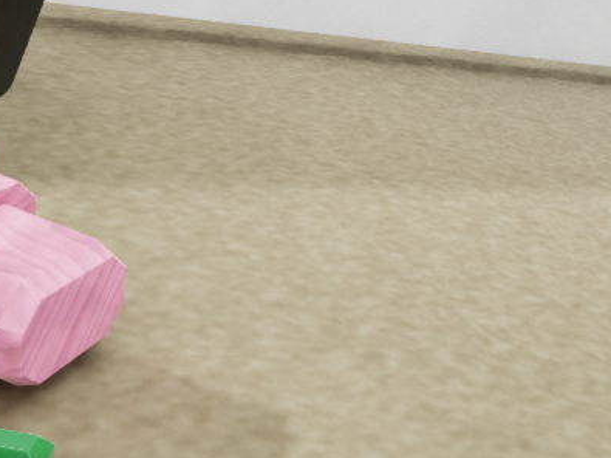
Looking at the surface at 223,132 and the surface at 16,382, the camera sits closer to the surface at 16,382.
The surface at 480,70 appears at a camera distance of 548 millimeters.
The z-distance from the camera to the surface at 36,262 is 200 millimeters.
